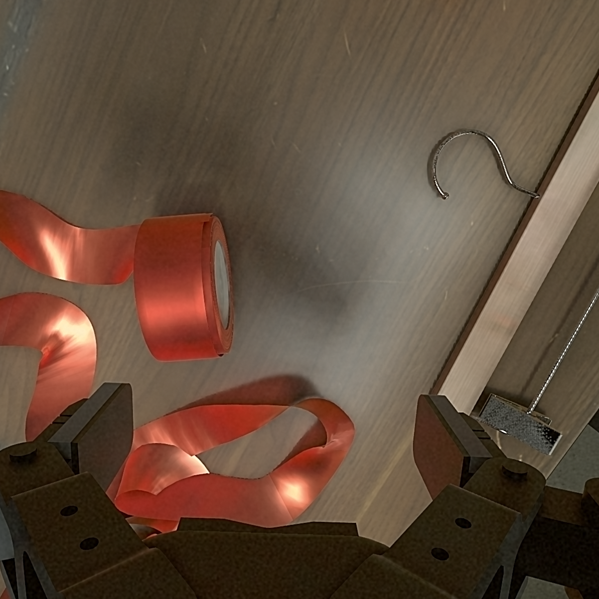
farther from camera (the red orange ribbon @ x=192, y=292 vs the wooden hanger @ x=597, y=131) = The wooden hanger
spatial distance the wooden hanger @ x=597, y=131 to the red orange ribbon @ x=192, y=292 = 26.5 centimetres
range to point x=266, y=2 = 29.3 centimetres
point x=80, y=331 distance from lens = 33.3 centimetres
farther one between point x=72, y=26 and point x=563, y=426 = Point x=563, y=426
point x=299, y=359 range from camera = 34.3 centimetres
point x=444, y=160 camera range = 31.5 centimetres
